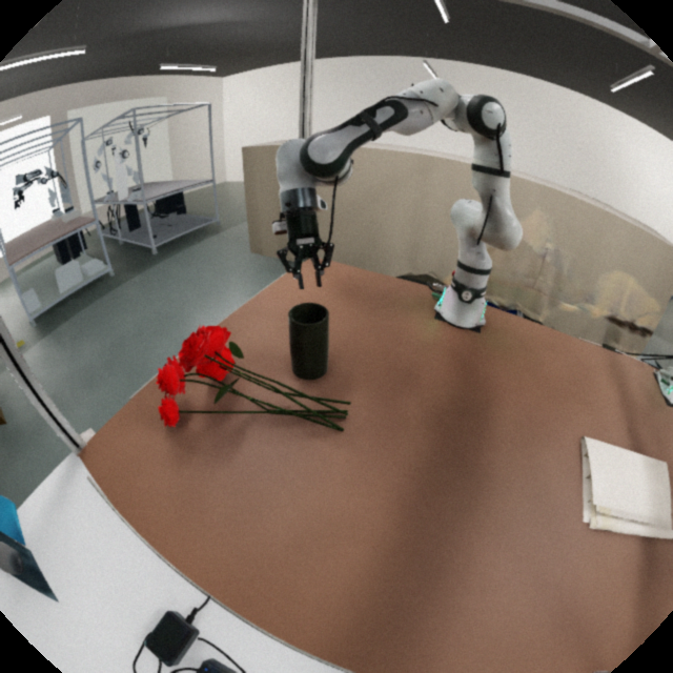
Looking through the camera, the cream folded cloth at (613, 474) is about 445 mm away.
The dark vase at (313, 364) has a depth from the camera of 690 mm.
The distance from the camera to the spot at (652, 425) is 559 mm.
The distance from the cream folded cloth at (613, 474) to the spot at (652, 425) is 399 mm.
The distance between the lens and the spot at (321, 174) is 532 mm.
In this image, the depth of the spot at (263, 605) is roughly 325 mm.
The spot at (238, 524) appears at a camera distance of 436 mm.
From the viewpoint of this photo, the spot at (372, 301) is 1032 mm away.
